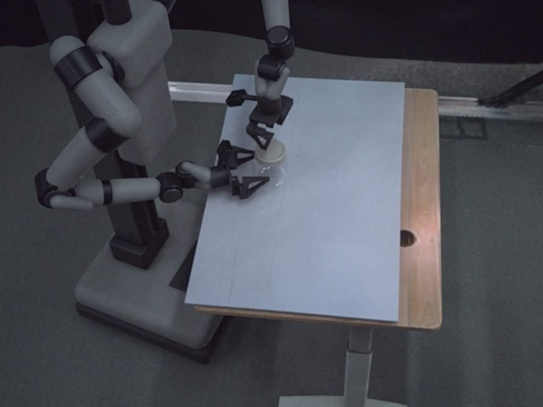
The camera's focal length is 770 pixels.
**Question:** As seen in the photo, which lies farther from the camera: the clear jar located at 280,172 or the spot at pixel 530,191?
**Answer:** The spot at pixel 530,191

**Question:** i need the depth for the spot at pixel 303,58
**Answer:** ~3.33 meters

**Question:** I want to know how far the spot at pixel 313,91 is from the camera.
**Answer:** ~2.23 meters

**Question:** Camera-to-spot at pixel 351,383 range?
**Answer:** ~2.10 meters

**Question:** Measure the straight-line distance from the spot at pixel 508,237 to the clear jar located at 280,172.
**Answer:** ~1.10 meters

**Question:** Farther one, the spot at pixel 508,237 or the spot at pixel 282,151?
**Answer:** The spot at pixel 508,237

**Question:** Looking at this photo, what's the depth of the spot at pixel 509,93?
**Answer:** ~2.94 meters

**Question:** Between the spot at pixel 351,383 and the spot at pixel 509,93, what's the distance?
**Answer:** ~1.42 meters

